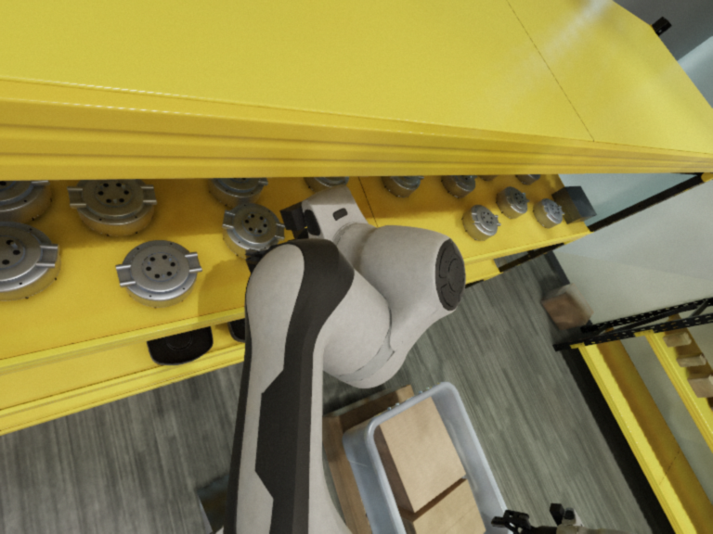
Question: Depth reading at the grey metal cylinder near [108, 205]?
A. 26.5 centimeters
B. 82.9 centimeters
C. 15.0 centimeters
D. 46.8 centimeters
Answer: D

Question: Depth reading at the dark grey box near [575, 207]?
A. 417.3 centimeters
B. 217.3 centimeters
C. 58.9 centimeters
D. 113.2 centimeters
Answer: D

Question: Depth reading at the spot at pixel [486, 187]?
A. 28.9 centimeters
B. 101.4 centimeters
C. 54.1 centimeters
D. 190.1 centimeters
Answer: B

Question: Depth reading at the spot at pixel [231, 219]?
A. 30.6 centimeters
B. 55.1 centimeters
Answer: B

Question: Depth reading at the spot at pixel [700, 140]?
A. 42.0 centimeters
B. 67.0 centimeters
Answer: B

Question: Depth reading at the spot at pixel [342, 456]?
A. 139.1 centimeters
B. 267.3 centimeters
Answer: A

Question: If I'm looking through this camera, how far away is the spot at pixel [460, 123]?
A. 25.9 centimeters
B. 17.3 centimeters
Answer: A

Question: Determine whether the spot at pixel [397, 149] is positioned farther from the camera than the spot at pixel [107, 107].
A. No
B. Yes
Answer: B

